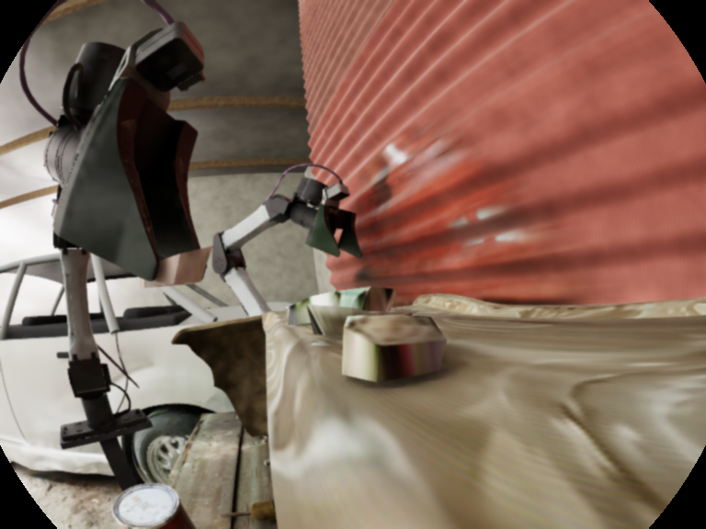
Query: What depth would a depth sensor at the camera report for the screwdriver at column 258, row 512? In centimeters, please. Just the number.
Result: 18.3
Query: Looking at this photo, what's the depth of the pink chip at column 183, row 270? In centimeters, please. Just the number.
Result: 11.1
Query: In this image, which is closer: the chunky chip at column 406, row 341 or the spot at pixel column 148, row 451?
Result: chunky chip at column 406, row 341
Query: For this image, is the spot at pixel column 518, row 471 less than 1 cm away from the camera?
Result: no
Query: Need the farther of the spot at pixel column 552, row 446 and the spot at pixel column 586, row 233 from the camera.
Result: spot at pixel column 586, row 233
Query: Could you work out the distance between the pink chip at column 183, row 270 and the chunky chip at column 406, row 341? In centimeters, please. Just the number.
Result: 10.6
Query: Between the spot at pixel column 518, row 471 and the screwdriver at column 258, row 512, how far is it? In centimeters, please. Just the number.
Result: 30.0
